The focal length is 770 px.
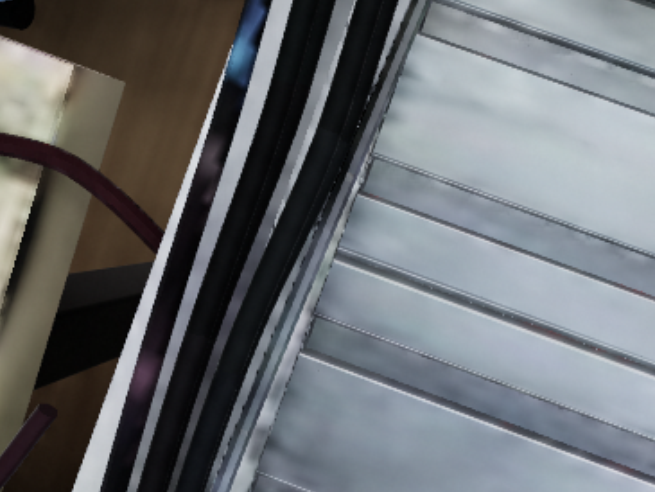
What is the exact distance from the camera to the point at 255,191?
177 millimetres

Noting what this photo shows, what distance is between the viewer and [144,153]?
0.992m

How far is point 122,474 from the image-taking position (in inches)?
7.37

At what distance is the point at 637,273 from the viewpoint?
0.570ft

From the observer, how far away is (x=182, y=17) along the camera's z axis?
0.975 meters

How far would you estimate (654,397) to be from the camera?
0.168 meters

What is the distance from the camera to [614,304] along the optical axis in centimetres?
16.9

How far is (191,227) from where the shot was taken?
18.0 cm

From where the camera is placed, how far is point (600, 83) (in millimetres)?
173
